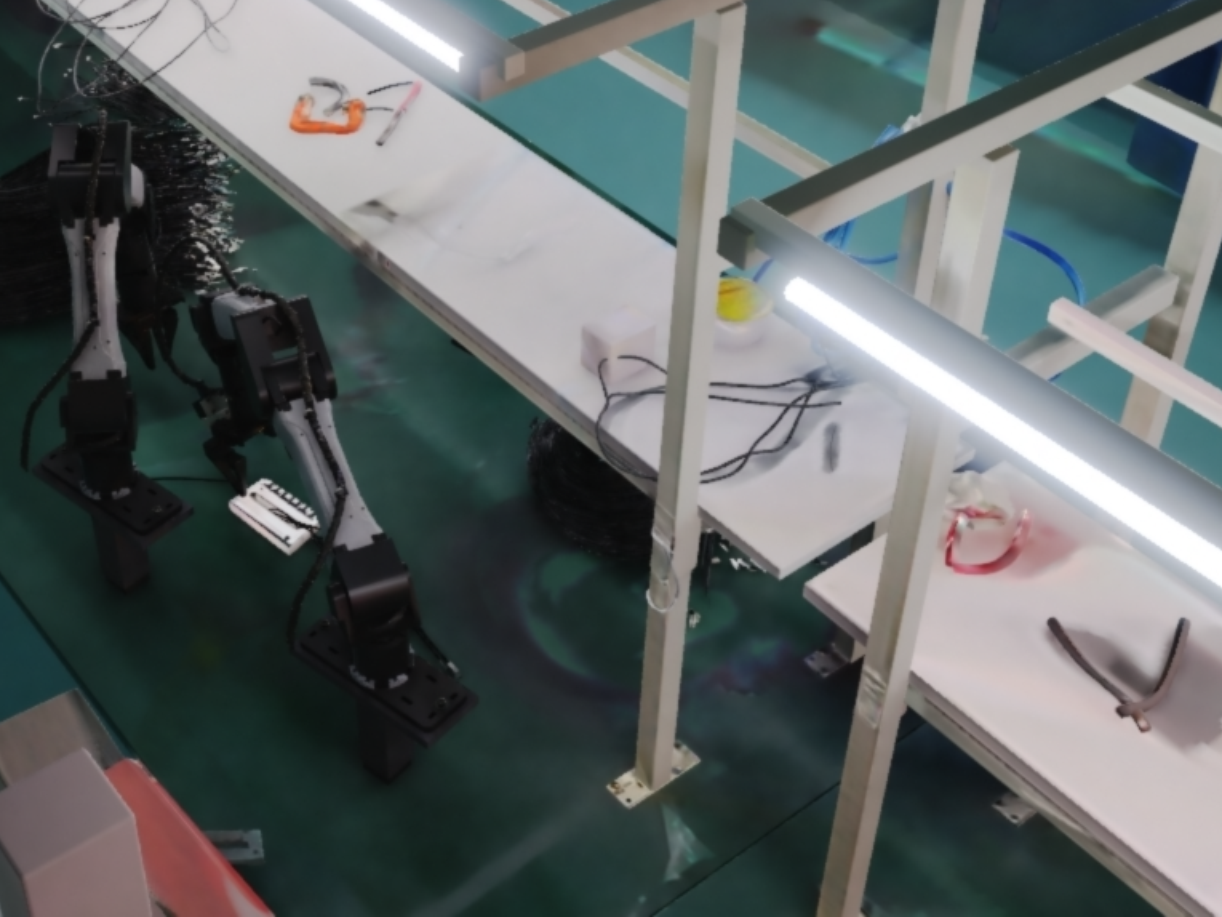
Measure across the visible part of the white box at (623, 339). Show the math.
Physical span ≈ 9.4 cm
Edges: (580, 363), (655, 323)
Apparent span = √((655 − 580)² + (363 − 323)²) = 85 px
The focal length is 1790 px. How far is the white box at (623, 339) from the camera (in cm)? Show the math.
Depth = focal length × physical span / apparent span = 1790 × 9.4 / 85 = 198.0 cm
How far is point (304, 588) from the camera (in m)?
1.92
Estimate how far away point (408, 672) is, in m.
1.97
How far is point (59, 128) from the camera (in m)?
2.19
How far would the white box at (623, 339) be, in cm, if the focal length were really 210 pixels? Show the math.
Depth = focal length × physical span / apparent span = 210 × 9.4 / 85 = 23.2 cm
